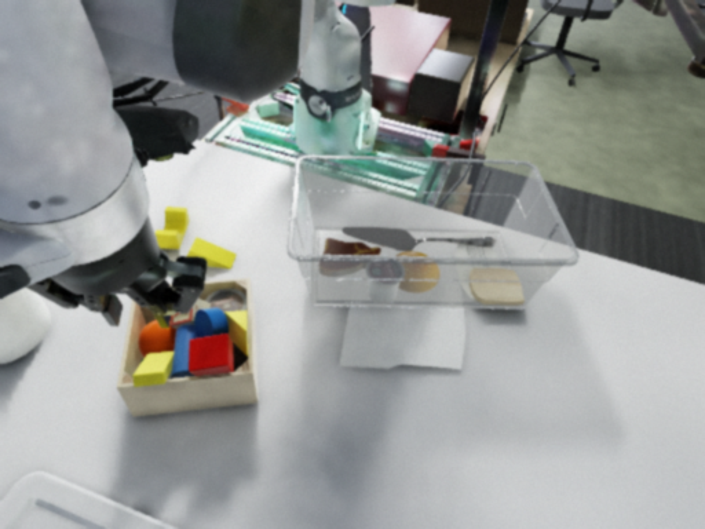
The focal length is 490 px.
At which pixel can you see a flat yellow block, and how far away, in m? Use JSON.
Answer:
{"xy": [146, 374], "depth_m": 0.474}

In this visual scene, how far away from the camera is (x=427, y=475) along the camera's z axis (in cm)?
50.1

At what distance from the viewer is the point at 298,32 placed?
0.253 m

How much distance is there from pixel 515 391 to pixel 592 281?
0.766 feet

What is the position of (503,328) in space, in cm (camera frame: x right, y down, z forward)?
(19.3, 8.2, 63.5)

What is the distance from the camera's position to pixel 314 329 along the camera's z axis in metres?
0.617

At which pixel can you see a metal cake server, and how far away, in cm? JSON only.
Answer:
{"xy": [372, 233], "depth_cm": 71.8}

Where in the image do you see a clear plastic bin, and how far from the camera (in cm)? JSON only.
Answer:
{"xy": [415, 283], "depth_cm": 60.1}

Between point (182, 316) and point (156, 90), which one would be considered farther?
point (182, 316)

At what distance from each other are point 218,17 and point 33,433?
48.0 centimetres

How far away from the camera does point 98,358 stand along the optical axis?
0.573 metres

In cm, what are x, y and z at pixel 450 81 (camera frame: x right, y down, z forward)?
(22.3, -41.3, 111.9)

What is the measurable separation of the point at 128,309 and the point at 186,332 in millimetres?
143

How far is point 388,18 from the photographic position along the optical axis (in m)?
1.393

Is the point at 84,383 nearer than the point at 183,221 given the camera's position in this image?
Yes

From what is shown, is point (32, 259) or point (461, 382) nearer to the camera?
point (32, 259)

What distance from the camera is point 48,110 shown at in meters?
0.203

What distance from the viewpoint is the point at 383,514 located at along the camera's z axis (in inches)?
18.64

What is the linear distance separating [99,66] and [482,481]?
48.1 cm

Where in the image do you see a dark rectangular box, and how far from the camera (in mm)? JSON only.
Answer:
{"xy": [446, 81], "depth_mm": 1122}

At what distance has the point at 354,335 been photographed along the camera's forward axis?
61.1 cm
